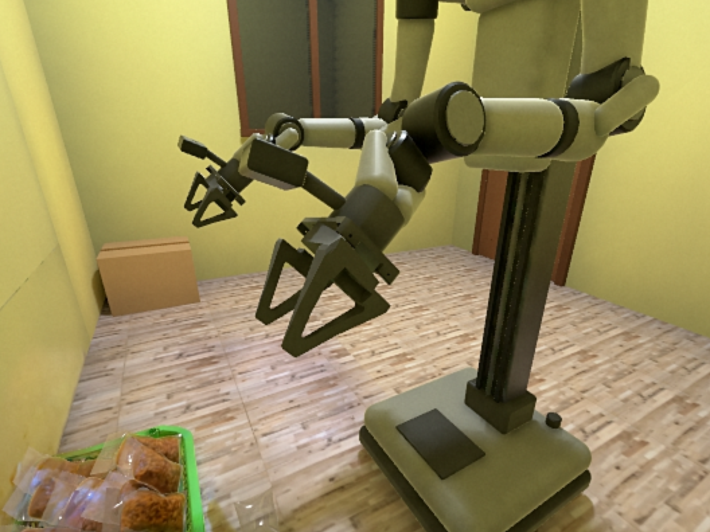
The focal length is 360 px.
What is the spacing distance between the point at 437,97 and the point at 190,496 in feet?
3.578

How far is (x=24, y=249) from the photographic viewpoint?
1.270m

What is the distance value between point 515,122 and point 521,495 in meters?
0.820

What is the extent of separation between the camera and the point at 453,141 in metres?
0.327

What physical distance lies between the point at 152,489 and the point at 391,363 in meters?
0.981

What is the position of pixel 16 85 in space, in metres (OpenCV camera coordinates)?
(-1.338, -0.712, 1.558)

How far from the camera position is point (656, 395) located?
1.360 metres

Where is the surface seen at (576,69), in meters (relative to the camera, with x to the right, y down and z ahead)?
(0.432, -0.380, 0.696)

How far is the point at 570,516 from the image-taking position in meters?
0.898

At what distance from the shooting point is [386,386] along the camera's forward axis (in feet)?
4.750

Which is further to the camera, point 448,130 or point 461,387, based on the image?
point 461,387

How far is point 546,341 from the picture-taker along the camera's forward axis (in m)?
1.771

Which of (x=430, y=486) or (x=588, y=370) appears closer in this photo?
(x=430, y=486)

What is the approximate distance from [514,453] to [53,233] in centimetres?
194.1

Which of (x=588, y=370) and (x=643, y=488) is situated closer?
(x=643, y=488)

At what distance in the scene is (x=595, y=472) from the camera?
102.8 cm

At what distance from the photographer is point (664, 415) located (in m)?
1.250
